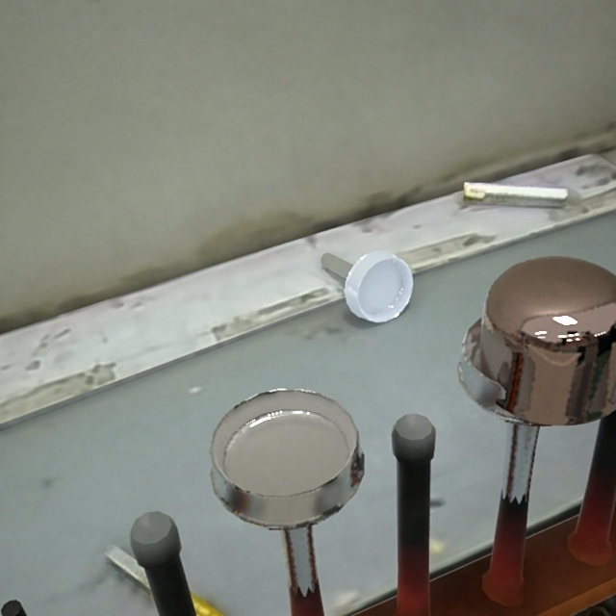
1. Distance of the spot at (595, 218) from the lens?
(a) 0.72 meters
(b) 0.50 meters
a
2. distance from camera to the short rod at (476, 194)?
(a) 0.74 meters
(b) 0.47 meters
a
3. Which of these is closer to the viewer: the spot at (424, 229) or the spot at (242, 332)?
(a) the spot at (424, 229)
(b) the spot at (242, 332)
b
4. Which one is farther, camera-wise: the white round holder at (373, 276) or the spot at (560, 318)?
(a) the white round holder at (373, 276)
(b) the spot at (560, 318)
a
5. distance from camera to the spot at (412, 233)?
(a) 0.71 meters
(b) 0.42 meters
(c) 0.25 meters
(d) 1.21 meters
a
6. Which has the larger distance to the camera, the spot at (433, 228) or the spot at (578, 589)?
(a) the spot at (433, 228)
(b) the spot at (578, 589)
a
